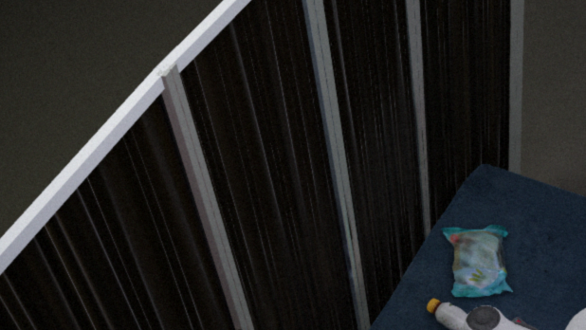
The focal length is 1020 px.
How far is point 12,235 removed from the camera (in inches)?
66.18

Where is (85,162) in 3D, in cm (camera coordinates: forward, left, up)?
(178.6, 36.4, 0.4)

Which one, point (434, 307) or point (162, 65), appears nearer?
point (162, 65)

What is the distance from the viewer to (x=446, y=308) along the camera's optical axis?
266.2cm

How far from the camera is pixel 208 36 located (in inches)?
78.91

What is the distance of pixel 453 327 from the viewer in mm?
2643

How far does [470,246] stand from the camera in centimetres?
282.6

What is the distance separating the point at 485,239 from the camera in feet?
9.30

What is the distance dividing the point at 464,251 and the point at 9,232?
58.43 inches

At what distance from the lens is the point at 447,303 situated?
8.771 feet

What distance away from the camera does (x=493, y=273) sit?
2.75 m

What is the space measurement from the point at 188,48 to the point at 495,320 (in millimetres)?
828

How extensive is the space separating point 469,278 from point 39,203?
4.568ft

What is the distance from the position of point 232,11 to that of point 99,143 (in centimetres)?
42.6

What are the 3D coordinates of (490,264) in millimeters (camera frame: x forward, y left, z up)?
(2768, -540, -271)

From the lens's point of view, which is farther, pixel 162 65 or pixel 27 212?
pixel 162 65

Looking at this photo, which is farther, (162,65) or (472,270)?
(472,270)
